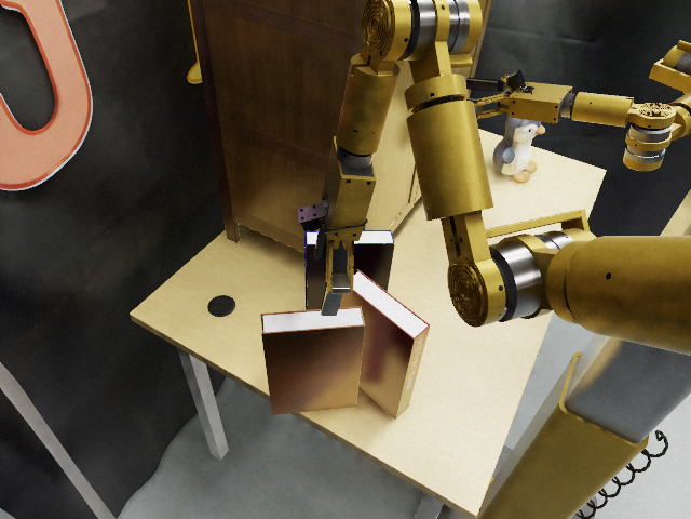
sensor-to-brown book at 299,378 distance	0.87 meters.
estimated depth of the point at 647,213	1.92 meters.
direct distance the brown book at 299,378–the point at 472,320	0.44 meters.
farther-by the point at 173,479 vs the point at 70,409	0.44 meters.
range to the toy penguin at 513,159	1.41 meters.
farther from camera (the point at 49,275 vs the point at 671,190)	The point at 671,190.
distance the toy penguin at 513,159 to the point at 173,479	1.39 meters.
